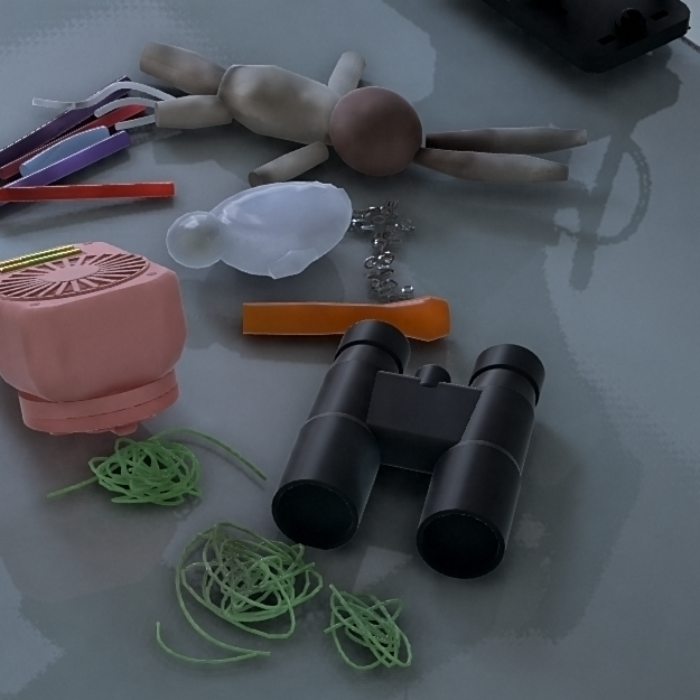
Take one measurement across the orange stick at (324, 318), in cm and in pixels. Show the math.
Physical size ~ 9.3 cm
Opposite edges: (243, 318), (450, 318)
Size in pixels = 450 - 243 = 207 px
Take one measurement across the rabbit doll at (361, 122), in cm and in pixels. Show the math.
Physical size ~ 20.6 cm
Opposite edges: (154, 111), (586, 135)
Size in pixels = sqrt((586 - 154)**2 + (135 - 111)**2) = 433 px
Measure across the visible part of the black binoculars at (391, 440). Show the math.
Physical size ~ 9.6 cm
Opposite edges: (304, 421), (522, 470)
Size in pixels = sqrt((522 - 304)**2 + (470 - 421)**2) = 223 px
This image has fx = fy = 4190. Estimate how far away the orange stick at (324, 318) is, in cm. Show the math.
Depth = focal length * physical size / size in pixels = 4190 * 9.3 / 207 = 188.2 cm
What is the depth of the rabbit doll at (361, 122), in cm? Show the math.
Depth = focal length * physical size / size in pixels = 4190 * 20.6 / 433 = 199.3 cm
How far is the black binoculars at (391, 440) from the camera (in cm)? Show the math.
Depth = focal length * physical size / size in pixels = 4190 * 9.6 / 223 = 180.4 cm
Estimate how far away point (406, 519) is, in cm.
180.7
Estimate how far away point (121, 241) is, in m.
1.948
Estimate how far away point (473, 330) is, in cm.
190.6
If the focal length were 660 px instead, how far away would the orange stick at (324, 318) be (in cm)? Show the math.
Depth = focal length * physical size / size in pixels = 660 * 9.3 / 207 = 29.7 cm
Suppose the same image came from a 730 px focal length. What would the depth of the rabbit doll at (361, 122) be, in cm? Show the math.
Depth = focal length * physical size / size in pixels = 730 * 20.6 / 433 = 34.7 cm
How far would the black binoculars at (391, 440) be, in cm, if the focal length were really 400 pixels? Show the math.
Depth = focal length * physical size / size in pixels = 400 * 9.6 / 223 = 17.2 cm
